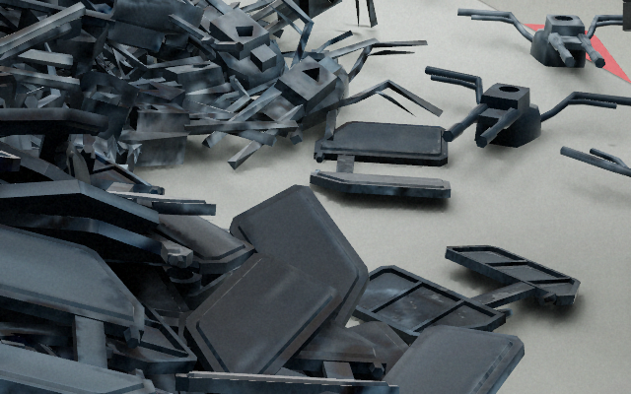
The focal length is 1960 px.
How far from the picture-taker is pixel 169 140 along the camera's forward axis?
2.027 ft

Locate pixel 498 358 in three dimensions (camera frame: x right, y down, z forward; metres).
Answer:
(0.037, 0.033, 0.399)

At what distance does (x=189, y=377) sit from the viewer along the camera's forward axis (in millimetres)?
363

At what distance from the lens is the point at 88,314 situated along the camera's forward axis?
359mm

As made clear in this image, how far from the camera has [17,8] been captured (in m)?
0.614

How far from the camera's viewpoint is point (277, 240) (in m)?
0.471

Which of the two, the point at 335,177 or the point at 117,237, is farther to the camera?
the point at 335,177

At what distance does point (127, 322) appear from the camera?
36.2cm

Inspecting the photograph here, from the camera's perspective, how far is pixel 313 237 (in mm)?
470

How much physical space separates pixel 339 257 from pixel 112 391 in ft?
0.480

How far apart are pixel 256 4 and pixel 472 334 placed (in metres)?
0.368

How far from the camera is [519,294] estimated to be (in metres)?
0.517

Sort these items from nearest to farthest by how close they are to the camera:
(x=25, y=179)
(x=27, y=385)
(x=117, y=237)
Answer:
1. (x=27, y=385)
2. (x=117, y=237)
3. (x=25, y=179)

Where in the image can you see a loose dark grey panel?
(351,144)

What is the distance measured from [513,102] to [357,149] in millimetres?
57

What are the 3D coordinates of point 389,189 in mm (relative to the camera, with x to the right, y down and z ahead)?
(23, -2, 593)

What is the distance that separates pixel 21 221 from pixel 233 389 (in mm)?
56

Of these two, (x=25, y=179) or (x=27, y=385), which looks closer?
(x=27, y=385)
